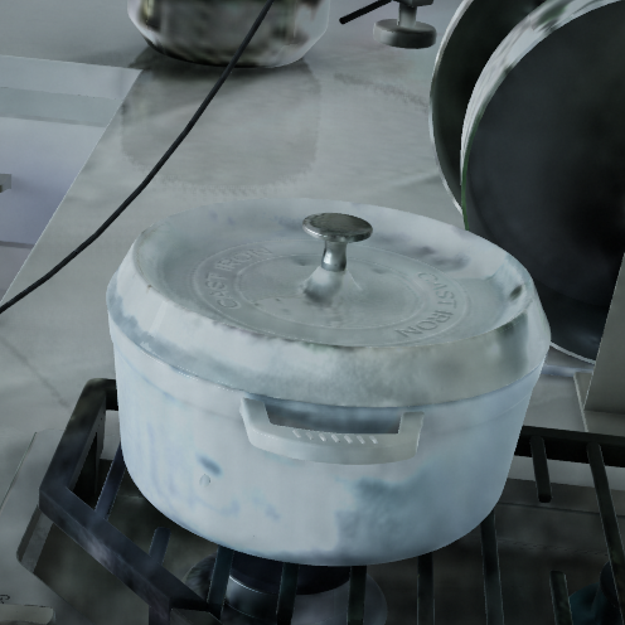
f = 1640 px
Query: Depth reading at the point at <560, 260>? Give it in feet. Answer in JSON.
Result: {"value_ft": 4.3}
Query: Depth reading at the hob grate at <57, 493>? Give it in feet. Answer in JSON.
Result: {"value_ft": 3.0}
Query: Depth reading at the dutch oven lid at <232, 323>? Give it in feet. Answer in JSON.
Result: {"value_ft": 2.8}
